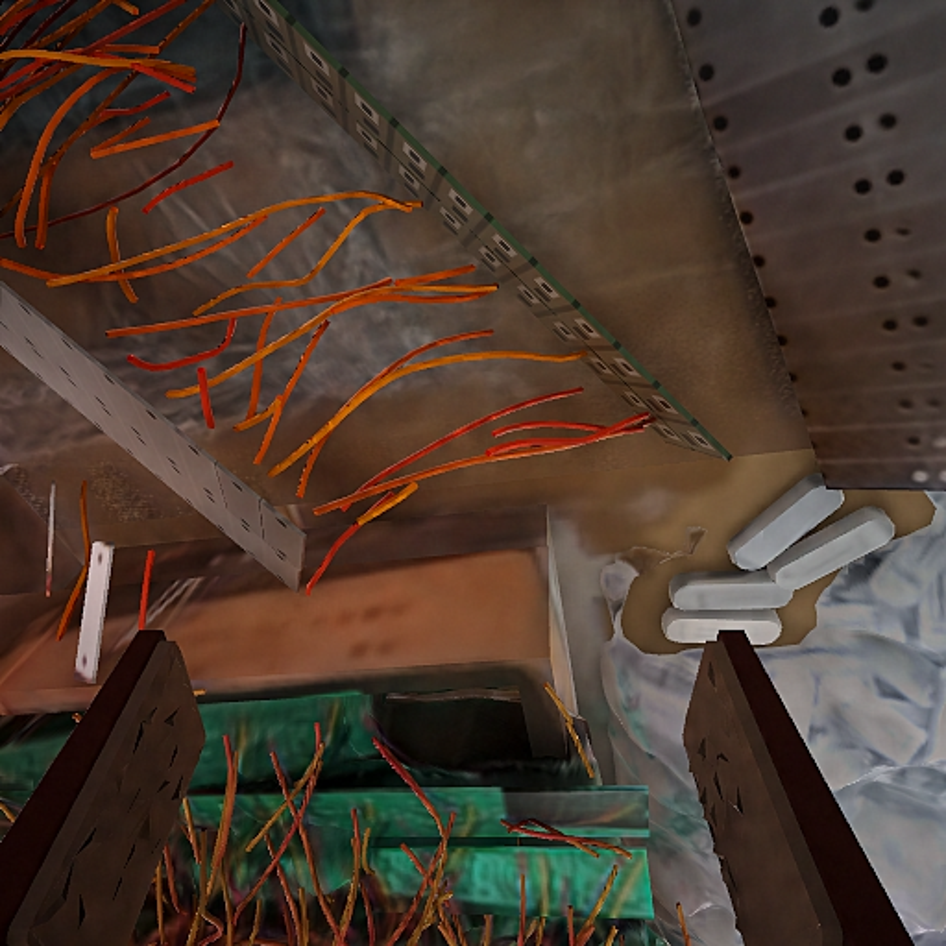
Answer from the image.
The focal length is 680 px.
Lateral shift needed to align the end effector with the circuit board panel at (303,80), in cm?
left 4.9 cm

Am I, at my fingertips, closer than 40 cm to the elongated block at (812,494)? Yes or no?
yes

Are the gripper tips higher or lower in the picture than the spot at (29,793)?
higher

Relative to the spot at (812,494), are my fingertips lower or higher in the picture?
lower

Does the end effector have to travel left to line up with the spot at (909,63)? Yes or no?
no

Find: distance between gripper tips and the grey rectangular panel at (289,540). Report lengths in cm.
around 10.9 cm

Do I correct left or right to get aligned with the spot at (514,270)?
right

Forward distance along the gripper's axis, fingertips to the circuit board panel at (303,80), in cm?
around 18.0 cm

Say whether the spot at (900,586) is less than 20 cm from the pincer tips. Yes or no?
no

